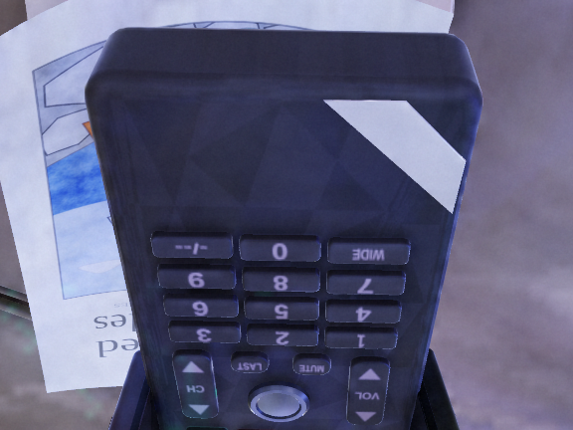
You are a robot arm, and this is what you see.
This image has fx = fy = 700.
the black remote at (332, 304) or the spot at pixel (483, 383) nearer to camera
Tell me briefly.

The black remote at (332, 304).

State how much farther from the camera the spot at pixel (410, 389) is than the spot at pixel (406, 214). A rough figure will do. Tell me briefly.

3 cm.

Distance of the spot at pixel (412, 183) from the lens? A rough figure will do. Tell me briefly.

Roughly 10 cm.

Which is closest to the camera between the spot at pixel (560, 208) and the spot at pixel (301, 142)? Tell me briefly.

Closer: the spot at pixel (301, 142)

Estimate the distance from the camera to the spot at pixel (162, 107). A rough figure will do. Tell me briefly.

10 cm.

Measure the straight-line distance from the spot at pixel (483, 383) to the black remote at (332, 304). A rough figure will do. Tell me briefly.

Around 22 cm, point to point.

